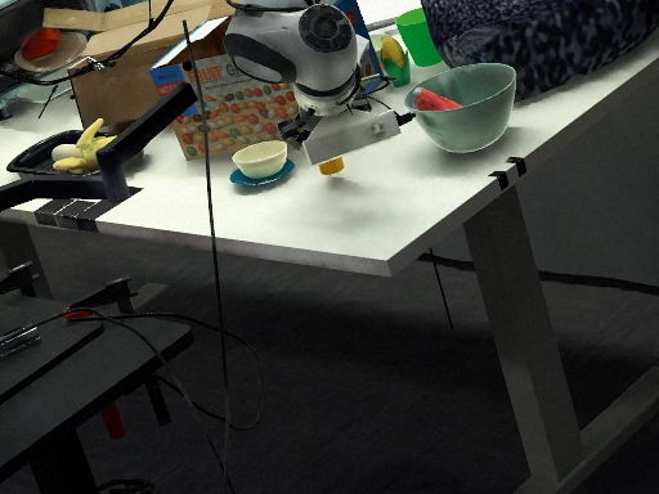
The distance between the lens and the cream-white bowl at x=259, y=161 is 3.11m.
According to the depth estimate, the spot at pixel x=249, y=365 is 4.37m from the camera.
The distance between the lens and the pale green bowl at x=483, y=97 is 3.09m.
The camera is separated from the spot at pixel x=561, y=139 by 3.02m.
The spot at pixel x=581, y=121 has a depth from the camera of 3.05m.
